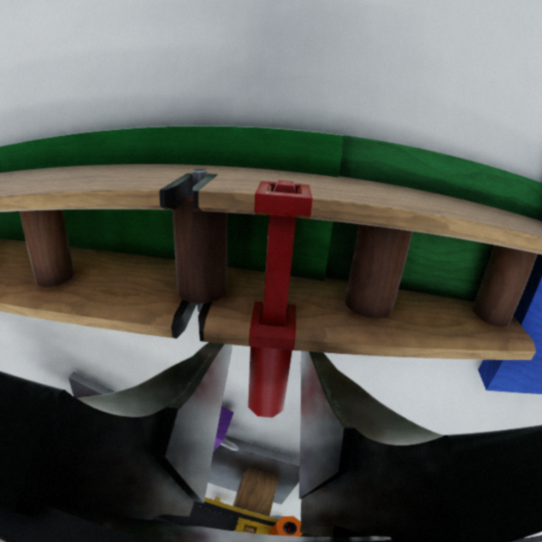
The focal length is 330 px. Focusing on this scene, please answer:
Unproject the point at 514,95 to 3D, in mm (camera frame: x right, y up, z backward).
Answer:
(101, 75, -100)

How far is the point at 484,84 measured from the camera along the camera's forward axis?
102 mm

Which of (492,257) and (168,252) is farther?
(168,252)

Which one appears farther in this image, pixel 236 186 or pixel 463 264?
pixel 463 264

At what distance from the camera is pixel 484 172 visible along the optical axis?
0.378 ft

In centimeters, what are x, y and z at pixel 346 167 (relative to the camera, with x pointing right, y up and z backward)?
(3.0, 4.2, -12.8)

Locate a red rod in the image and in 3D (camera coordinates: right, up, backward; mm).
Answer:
[279, 259], at (3, 4, -105)

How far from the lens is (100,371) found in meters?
0.222

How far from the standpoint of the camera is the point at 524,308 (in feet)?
0.402

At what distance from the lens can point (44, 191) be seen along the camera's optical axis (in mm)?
95

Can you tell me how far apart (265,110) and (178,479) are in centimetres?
13.2

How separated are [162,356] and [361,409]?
0.518 ft

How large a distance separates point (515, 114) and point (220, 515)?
0.274 meters

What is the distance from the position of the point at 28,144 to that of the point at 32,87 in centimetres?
3.5

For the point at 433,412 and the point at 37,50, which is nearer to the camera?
the point at 37,50

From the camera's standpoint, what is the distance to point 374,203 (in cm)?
9.3

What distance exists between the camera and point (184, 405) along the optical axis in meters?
0.065

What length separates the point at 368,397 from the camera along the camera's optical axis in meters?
0.079
